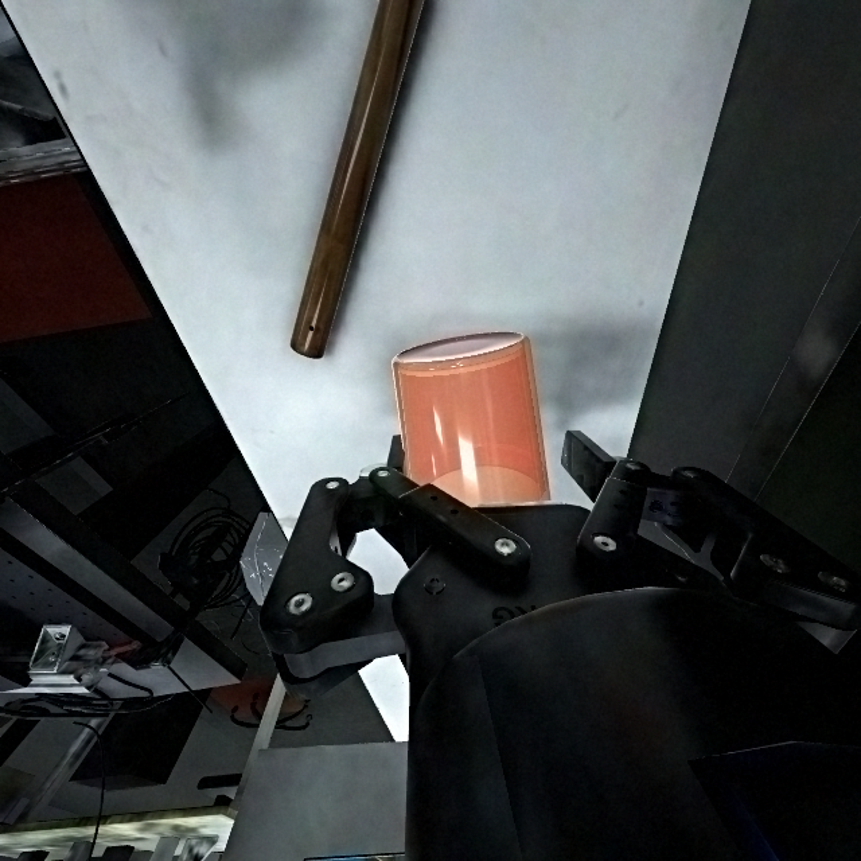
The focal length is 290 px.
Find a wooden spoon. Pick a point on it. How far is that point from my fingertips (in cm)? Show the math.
Where the fingertips would meet: at (482, 438), depth ≈ 17.5 cm
Wooden spoon: at (343, 187), depth ≈ 11.3 cm
Ahead = object depth − fingertip depth = 11.3 − 17.5 = -6.2 cm
Right of the fingertips ≈ -6.3 cm
Down from the fingertips ≈ -9.8 cm
Distance = √(ahead² + right² + down²) = √((-6.2)² + (-6.3)² + (-9.8)²) = 13.2 cm
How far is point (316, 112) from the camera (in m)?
0.112
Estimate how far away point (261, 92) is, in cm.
10.9
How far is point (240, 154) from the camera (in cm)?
11.7
